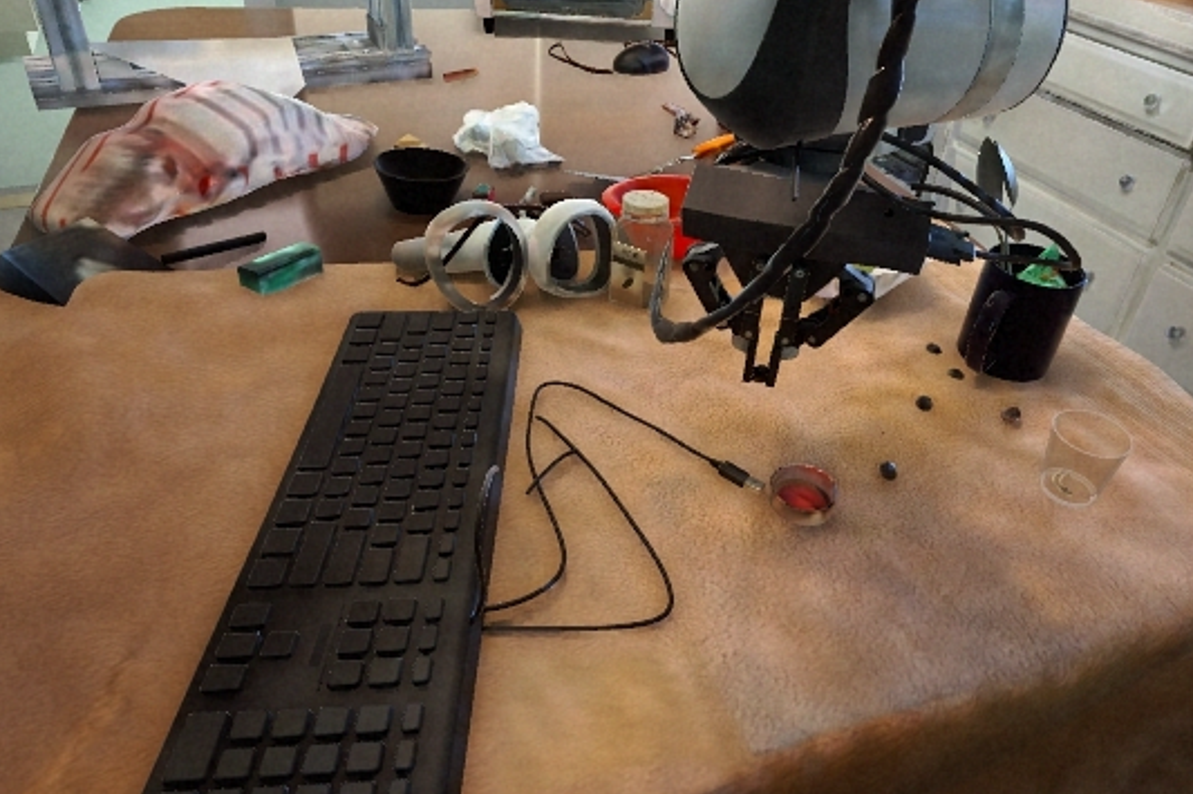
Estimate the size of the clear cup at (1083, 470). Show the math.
Actual size ≈ 6.8 cm
Opposite edges: (1075, 507), (1097, 413)
Size in pixels = √((1097 − 1075)² + (507 − 413)²) = 97 px
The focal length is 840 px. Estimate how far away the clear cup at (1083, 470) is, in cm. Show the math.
Distance = focal length × actual size ÷ size in pixels = 840 × 6.8 ÷ 97 = 58.9 cm
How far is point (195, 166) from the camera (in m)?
0.802
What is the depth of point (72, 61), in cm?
98.4
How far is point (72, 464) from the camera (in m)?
0.521
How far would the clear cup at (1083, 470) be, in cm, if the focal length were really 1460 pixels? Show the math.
Distance = focal length × actual size ÷ size in pixels = 1460 × 6.8 ÷ 97 = 102.4 cm
